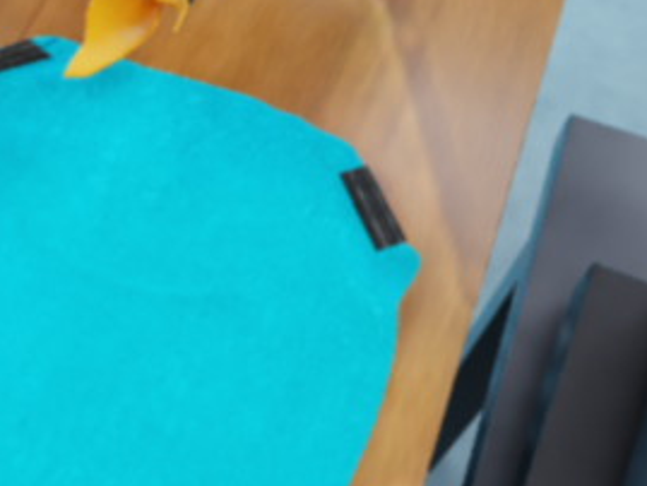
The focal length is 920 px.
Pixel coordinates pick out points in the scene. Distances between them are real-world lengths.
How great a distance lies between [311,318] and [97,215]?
0.415 ft

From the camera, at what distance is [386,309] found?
0.474 metres

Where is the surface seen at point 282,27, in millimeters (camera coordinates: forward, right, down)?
(562, -26, -134)

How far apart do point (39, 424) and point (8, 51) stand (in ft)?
0.757

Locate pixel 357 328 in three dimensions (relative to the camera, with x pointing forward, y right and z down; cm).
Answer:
(47.0, 1.5, 4.2)

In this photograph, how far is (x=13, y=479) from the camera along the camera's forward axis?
412 millimetres

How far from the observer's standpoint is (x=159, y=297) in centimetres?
46.3

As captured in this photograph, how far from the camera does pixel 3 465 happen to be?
0.414 metres

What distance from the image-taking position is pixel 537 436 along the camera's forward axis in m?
0.507

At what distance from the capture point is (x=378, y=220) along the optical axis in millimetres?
501

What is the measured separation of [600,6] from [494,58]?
117.1cm

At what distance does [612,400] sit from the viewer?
0.516 m

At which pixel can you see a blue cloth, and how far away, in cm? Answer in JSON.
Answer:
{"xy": [90, 261], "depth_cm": 46.7}

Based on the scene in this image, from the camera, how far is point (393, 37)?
56.7 centimetres
